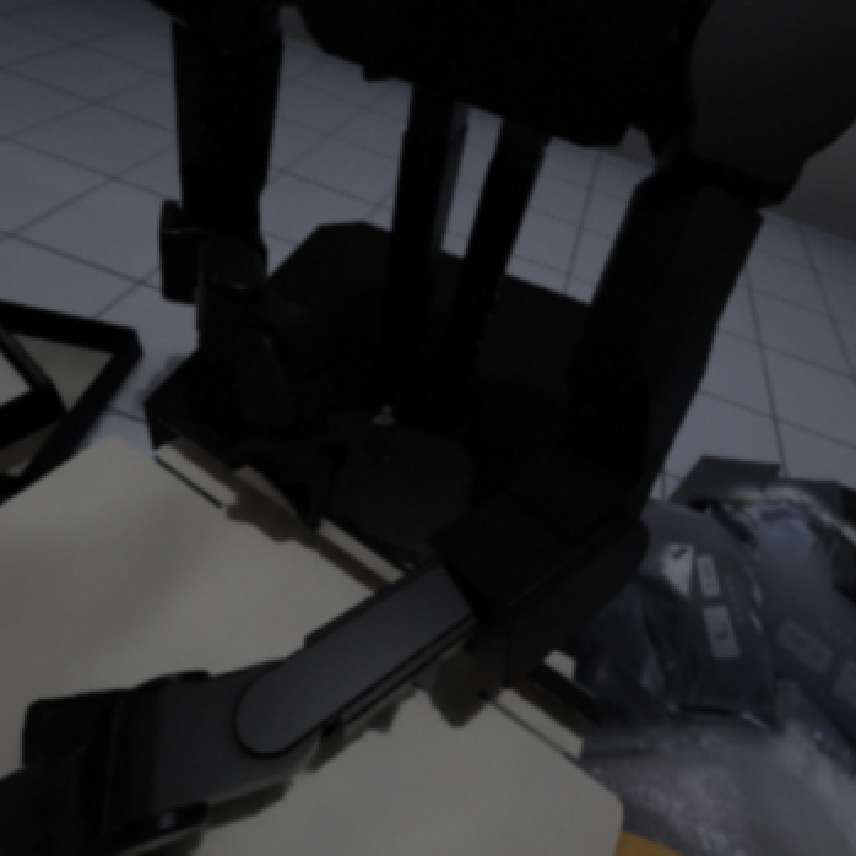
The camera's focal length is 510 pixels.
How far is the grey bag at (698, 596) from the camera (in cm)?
81.7
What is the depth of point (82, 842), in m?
0.265
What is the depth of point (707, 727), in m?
0.707
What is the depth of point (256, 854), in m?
0.371
